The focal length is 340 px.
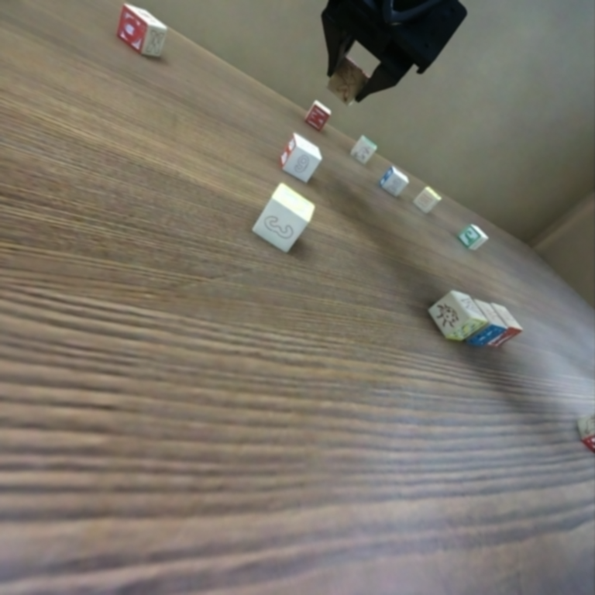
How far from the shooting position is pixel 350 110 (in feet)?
2.036

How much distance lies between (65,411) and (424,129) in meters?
0.766

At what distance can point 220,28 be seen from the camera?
0.485 m

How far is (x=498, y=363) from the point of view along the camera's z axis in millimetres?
325

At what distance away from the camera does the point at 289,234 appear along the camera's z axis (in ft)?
0.774

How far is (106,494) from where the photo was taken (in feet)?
0.329

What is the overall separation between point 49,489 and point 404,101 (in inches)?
28.83

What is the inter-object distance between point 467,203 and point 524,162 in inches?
5.83

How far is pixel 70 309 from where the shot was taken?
131 mm

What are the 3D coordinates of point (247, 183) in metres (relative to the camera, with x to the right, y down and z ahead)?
(-0.042, -0.096, 0.285)

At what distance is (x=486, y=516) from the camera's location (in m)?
0.181

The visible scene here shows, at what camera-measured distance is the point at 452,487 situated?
0.181 meters

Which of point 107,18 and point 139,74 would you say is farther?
point 107,18

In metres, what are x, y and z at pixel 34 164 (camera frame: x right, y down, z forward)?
(-0.131, -0.066, 0.169)

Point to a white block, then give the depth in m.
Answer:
[141, 26], 0.329 m

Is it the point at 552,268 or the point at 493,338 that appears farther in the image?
the point at 552,268

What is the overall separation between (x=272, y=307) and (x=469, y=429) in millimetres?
155

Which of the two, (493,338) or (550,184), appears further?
(550,184)
